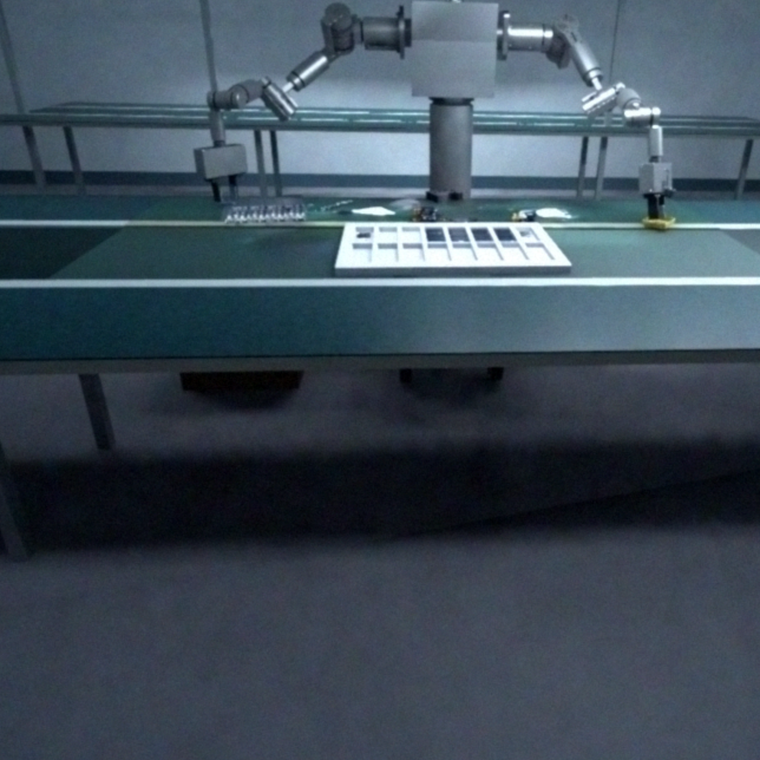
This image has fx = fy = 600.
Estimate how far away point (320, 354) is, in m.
1.008
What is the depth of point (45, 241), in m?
1.529
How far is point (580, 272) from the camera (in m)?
1.438
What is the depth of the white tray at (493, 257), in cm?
148.5
